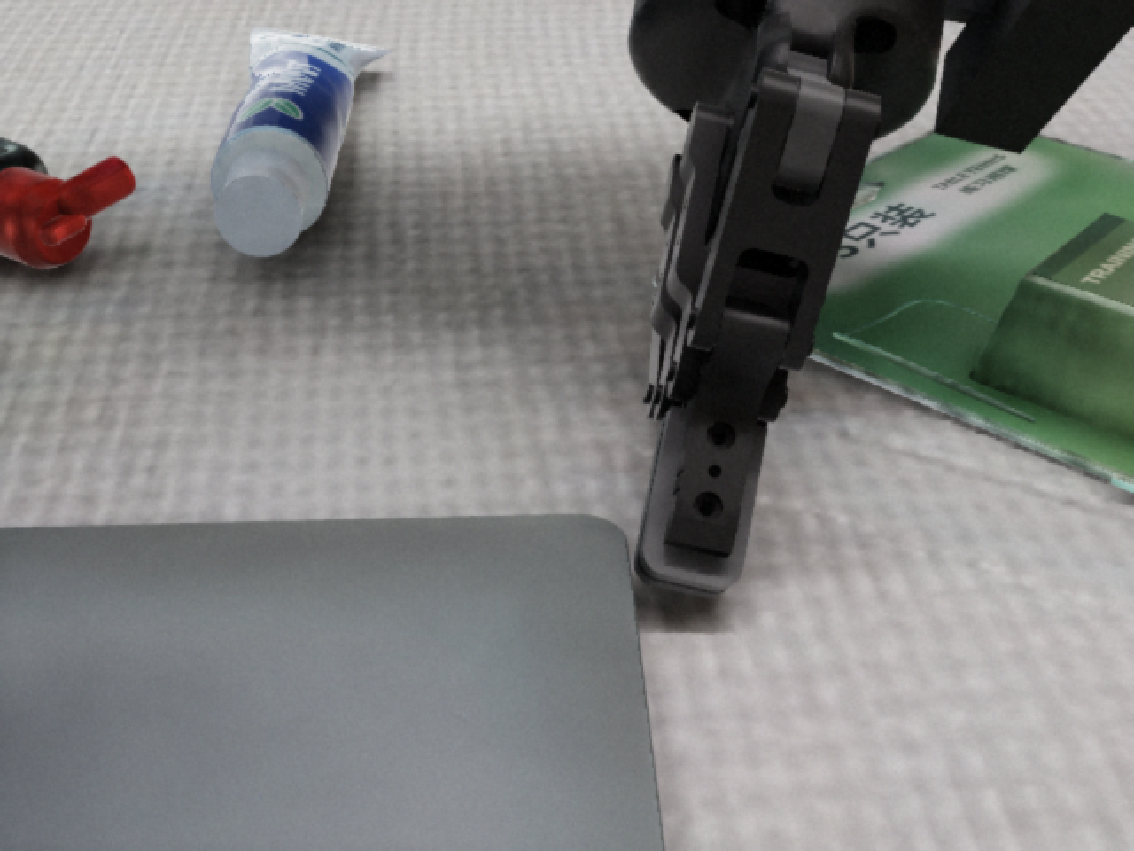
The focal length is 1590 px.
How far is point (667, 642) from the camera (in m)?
0.343
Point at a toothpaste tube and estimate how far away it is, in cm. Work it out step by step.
Location: (280, 112)
Endpoints: (227, 125), (337, 157)
Size in the image = √((337 - 227)² + (157 - 125)²) = 115 px
Real size ≈ 3.6 cm
Depth = focal length · real size / size in the image = 1590 · 3.6 / 115 = 49.8 cm
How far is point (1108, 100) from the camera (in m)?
0.619
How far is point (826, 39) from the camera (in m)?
0.345
